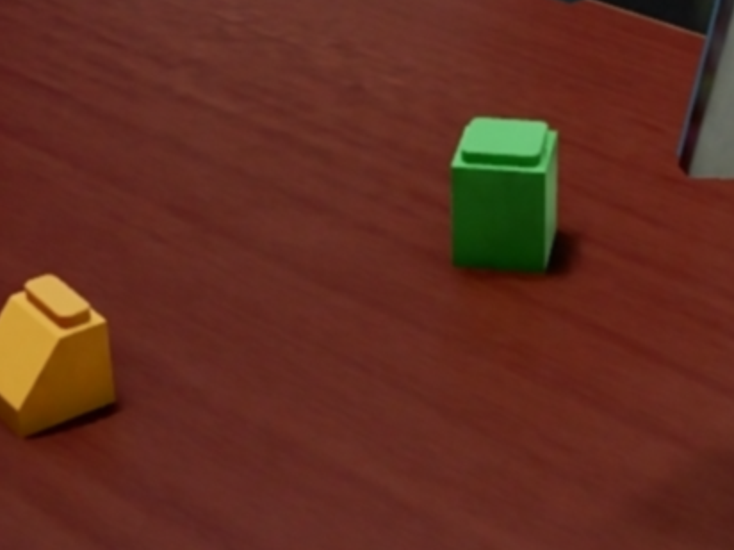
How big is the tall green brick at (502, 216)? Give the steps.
Real size ≈ 5.1 cm
Opposite edges: (501, 270), (505, 119)
Apparent size = √((505 − 501)² + (270 − 119)²) = 151 px
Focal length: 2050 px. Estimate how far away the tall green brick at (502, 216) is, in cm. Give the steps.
Depth = focal length × real size ÷ apparent size = 2050 × 5.1 ÷ 151 = 69.2 cm
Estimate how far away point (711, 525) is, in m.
0.567
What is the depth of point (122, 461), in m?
0.596
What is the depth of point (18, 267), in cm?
69.8
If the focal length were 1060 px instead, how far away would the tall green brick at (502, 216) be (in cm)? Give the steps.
Depth = focal length × real size ÷ apparent size = 1060 × 5.1 ÷ 151 = 35.8 cm
